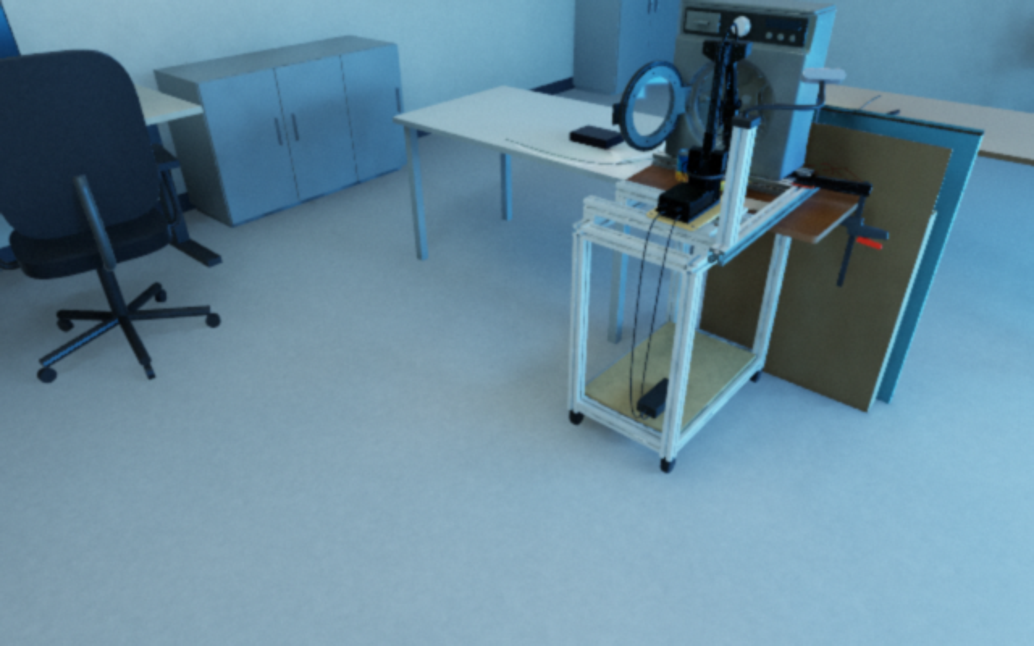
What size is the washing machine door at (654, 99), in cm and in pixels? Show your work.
Actual size: about 25.3 cm
Endpoints: (627, 143), (675, 67)
Size in the image = sqrt((675 - 627)^2 + (143 - 67)^2) = 90 px
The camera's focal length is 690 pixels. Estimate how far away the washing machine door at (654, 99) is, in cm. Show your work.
Distance from the camera = focal length * actual size / size in the image = 690 * 25.3 / 90 = 194.0 cm
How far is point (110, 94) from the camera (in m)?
2.098
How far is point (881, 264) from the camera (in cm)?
207.3
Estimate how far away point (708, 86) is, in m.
2.089
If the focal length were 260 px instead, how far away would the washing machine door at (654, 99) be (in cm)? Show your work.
Distance from the camera = focal length * actual size / size in the image = 260 * 25.3 / 90 = 73.1 cm
